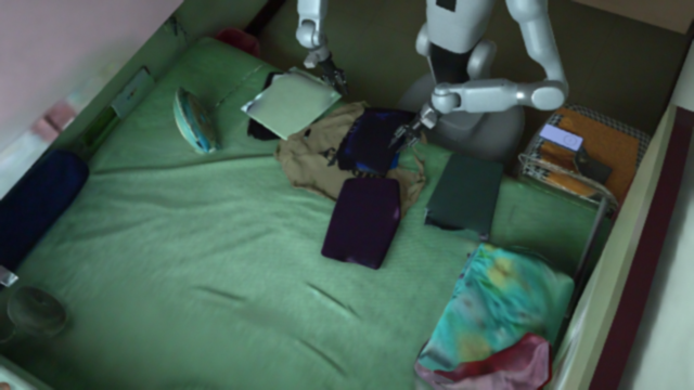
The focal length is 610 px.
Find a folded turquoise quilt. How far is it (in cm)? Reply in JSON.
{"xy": [488, 295], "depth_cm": 196.0}
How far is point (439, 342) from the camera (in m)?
1.887
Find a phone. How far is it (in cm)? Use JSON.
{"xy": [554, 138], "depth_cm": 239.9}
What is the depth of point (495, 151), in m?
2.626
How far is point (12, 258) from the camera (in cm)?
227.0
